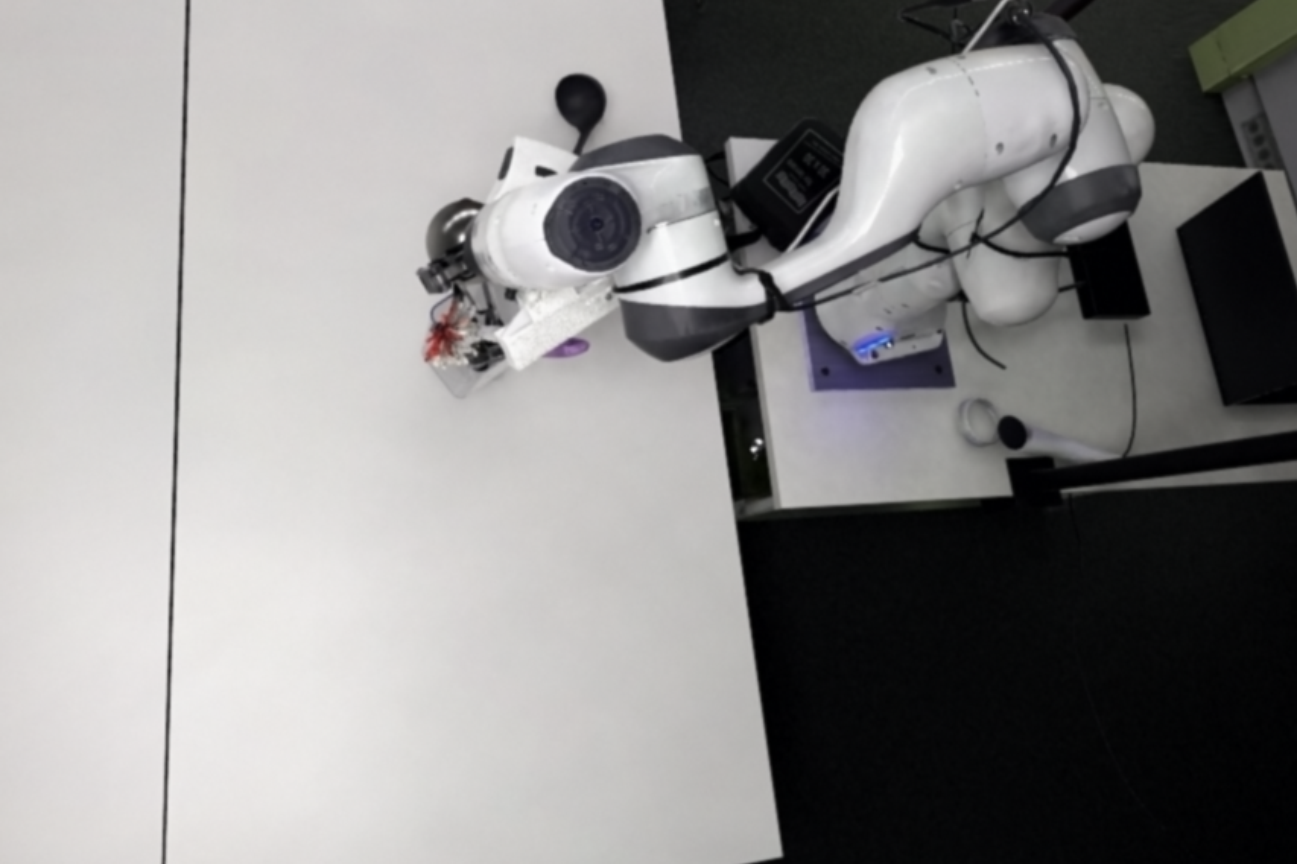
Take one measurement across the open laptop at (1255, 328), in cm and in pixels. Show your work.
Actual span ≈ 39.0 cm
Endpoints: (1216, 199), (1278, 404)
Span in pixels = √((1278 - 1216)² + (404 - 199)²) = 214 px
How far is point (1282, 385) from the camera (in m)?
1.531
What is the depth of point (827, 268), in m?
0.773
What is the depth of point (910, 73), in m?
0.770
